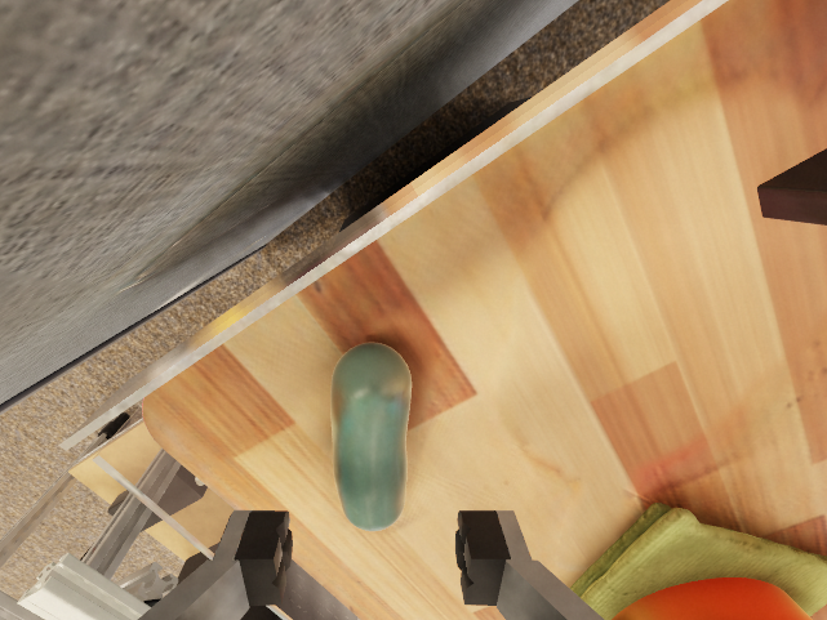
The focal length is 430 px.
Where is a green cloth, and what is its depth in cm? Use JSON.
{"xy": [671, 535], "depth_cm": 16.3}
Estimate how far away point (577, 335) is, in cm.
13.7
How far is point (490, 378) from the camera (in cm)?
14.4
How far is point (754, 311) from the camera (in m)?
0.13
